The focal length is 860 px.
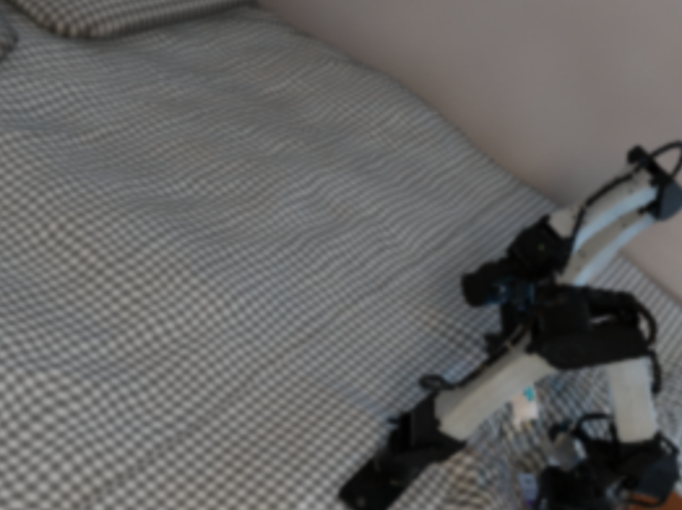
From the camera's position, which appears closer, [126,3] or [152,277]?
[152,277]

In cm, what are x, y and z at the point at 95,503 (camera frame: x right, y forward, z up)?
(-32.0, 113.4, -32.6)

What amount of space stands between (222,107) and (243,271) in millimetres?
526

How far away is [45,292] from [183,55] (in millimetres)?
819

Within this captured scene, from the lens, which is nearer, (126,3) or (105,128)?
(105,128)

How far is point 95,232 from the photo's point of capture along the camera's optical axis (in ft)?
4.871

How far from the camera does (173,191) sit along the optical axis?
165.0 cm

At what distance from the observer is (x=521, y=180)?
209.0 cm

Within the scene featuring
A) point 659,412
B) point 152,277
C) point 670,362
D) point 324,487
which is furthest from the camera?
point 670,362

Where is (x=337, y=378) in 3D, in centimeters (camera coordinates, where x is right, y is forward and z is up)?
(-0.6, 141.9, -20.6)

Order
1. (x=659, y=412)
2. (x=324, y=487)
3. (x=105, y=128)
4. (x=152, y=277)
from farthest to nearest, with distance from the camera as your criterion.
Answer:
(x=105, y=128) > (x=659, y=412) > (x=152, y=277) > (x=324, y=487)

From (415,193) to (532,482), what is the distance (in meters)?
0.723

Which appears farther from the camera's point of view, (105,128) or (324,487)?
(105,128)

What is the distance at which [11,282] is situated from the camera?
137.8 centimetres

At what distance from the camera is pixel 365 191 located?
1816 mm

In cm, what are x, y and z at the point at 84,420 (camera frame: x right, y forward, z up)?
(-35.7, 122.1, -23.2)

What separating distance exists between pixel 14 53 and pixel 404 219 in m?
0.828

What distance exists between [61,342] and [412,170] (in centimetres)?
92.4

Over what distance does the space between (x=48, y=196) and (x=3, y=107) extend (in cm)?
23.9

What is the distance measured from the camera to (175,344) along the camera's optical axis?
1382 millimetres

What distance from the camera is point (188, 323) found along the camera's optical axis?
4.643ft

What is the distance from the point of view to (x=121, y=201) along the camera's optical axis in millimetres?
1560

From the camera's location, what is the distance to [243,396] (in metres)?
1.337
